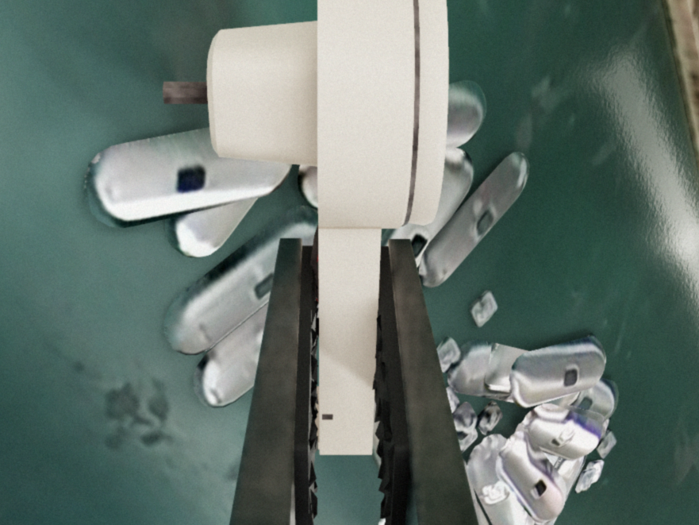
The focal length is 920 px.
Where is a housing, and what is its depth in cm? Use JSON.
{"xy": [385, 167], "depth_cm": 13.2}
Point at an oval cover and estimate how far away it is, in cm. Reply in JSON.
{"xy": [474, 218], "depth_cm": 28.4}
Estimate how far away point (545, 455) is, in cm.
34.4
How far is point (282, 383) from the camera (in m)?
0.133
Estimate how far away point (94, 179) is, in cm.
20.8
